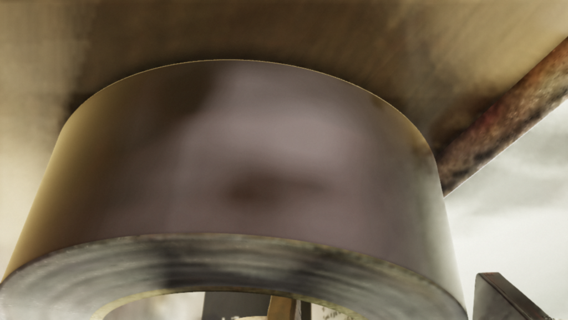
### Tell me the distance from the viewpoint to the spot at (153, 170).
That's 10.4 centimetres.

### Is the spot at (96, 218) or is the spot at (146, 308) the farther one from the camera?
The spot at (146, 308) is deeper.

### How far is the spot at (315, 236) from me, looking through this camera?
9.6 centimetres.

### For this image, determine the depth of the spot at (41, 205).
The spot at (41, 205) sits about 11.8 centimetres away.

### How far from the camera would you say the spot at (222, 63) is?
Maybe 12.2 centimetres.

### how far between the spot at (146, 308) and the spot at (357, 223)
9.7 centimetres or so.

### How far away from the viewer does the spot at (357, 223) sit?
The spot at (357, 223) sits about 10.2 centimetres away.

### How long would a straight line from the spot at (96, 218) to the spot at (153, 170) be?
1.5 centimetres

